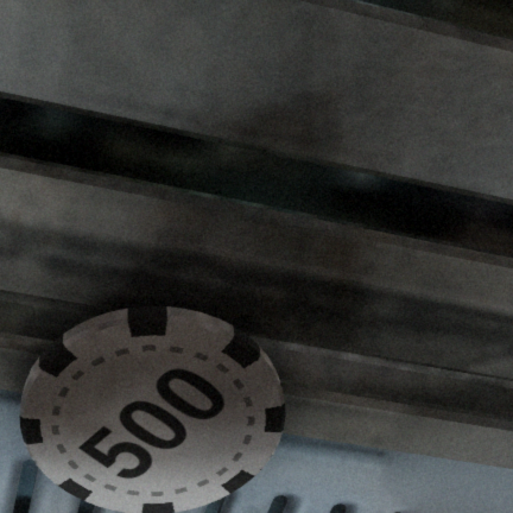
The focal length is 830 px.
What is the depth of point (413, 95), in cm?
10.7
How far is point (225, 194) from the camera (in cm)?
12.0
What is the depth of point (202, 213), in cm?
11.5
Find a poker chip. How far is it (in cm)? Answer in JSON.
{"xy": [115, 432], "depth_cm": 12.4}
